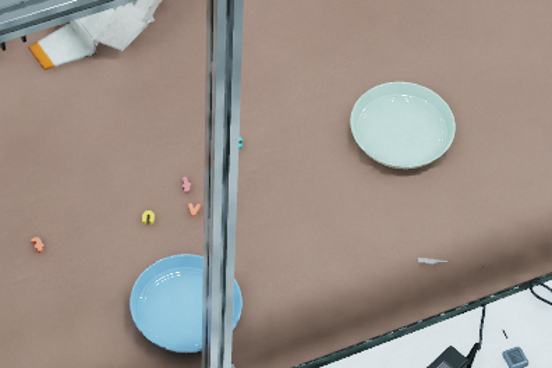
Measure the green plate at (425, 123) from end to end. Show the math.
Physical size ≈ 19.7 cm
Endpoints: (351, 125), (455, 125)
Apparent size = 455 − 351 = 104 px
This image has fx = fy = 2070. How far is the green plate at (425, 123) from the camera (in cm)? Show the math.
Depth = focal length × physical size ÷ apparent size = 2070 × 19.7 ÷ 104 = 392.1 cm
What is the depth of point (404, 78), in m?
4.043
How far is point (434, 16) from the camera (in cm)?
414.9
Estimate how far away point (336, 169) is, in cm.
390.0
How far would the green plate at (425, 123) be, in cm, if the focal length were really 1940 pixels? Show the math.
Depth = focal length × physical size ÷ apparent size = 1940 × 19.7 ÷ 104 = 367.5 cm
